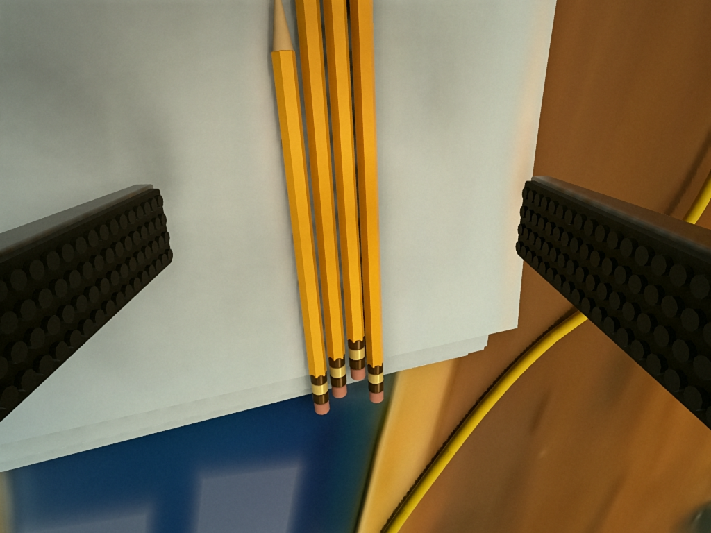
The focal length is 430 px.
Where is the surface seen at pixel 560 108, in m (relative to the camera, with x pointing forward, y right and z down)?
(0.200, 0.095, -0.073)

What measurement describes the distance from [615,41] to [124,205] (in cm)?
21.8

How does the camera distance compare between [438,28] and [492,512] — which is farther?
[492,512]

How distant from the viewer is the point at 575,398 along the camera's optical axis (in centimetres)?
27.8

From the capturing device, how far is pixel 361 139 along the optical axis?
0.511 ft

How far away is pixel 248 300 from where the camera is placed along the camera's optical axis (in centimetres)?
16.7

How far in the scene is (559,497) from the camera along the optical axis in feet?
1.02

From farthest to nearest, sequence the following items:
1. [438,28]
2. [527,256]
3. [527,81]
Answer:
[527,81], [438,28], [527,256]

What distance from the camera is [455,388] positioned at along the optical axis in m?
0.23

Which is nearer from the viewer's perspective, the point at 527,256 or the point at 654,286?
the point at 654,286

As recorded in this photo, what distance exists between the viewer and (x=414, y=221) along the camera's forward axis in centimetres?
18.2

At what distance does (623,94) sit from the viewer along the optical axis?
8.27 inches

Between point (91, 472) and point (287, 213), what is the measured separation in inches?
5.22

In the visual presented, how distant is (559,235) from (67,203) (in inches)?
5.52

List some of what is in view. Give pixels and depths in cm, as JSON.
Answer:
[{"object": "yellow pencils", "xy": [364, 150], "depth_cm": 15.7}, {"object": "pencil", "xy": [296, 177], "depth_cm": 15.1}]

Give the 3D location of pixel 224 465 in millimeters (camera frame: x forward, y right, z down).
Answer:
(198, -60, 91)

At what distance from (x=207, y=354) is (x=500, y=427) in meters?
0.18

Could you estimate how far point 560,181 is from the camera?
0.10 metres
